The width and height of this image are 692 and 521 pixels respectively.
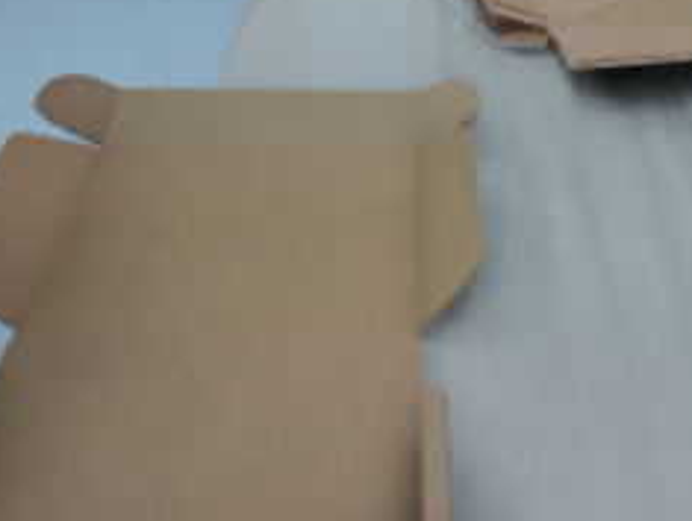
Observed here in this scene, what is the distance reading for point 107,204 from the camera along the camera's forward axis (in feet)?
0.81

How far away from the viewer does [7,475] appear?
177 mm

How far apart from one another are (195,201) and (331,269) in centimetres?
6.9

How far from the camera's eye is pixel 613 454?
0.16 metres

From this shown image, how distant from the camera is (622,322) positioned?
0.19 meters

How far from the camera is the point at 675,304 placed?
19.4cm

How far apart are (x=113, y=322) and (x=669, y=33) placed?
30.8 centimetres

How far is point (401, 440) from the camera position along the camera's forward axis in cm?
17.2

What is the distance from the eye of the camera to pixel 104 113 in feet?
0.91

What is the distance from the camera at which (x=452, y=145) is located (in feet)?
0.75

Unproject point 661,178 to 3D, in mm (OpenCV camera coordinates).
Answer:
(140, -37, 234)

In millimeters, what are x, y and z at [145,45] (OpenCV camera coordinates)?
(-578, -641, 1754)

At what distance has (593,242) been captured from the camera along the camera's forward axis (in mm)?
215

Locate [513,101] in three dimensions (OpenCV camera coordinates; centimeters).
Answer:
(8.6, -8.0, 27.5)

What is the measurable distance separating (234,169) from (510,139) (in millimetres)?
127
